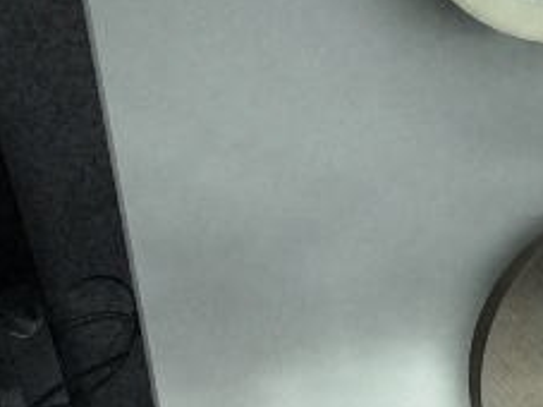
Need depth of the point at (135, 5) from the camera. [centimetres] The camera is 26.5 centimetres from the point at (135, 5).
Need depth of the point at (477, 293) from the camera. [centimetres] The camera is 27.9 centimetres from the point at (477, 293).
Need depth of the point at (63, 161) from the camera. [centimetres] The camera is 98.4 centimetres from the point at (63, 161).
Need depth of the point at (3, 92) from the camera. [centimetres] The camera is 97.7 centimetres from the point at (3, 92).
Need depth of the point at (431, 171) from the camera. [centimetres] The camera is 27.7 centimetres from the point at (431, 171).
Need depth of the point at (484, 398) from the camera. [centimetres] The camera is 26.3 centimetres from the point at (484, 398).
